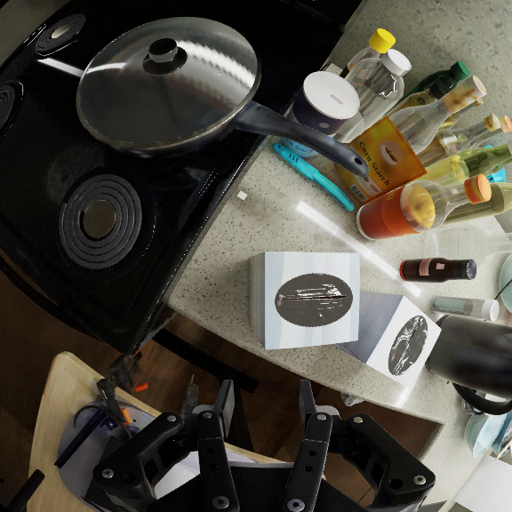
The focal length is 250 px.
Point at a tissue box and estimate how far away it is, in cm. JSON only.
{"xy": [323, 289], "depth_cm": 28.9}
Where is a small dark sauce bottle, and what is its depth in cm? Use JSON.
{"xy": [425, 267], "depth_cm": 39.2}
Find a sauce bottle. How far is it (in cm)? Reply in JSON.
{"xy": [398, 207], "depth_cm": 32.1}
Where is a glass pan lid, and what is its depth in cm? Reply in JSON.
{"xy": [132, 92], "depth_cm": 23.8}
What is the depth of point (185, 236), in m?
0.331
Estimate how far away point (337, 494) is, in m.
0.063
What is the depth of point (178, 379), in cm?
114.6
